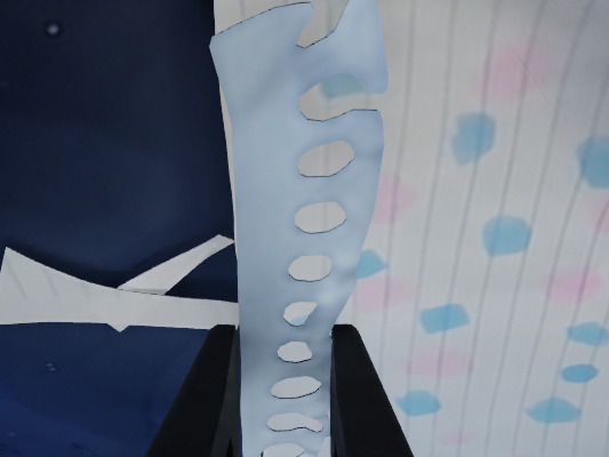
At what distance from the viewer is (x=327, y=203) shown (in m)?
0.167

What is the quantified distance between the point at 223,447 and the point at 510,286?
10.8 cm

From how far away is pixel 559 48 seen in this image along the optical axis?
0.149m

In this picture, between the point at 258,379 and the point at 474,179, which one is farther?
the point at 474,179

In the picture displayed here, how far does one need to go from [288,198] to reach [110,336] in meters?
0.133

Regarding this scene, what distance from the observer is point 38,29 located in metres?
0.149

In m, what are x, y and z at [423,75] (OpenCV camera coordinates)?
(0.022, -0.028, 0.150)

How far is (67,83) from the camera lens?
0.158m

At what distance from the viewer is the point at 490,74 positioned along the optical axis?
0.499 feet

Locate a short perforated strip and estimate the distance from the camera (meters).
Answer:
[259, 144], 0.089 meters

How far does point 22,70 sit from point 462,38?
8.2 cm

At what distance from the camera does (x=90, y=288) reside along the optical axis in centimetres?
19.5

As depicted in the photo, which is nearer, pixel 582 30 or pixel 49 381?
pixel 582 30

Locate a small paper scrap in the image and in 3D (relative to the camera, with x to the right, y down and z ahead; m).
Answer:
(160,282), at (-0.034, 0.013, 0.195)

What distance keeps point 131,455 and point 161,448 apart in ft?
0.585

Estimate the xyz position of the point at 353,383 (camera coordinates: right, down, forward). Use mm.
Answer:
(6, 19, 101)

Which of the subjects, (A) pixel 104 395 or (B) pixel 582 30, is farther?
(A) pixel 104 395

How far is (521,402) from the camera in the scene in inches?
8.67

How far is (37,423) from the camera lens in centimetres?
24.4
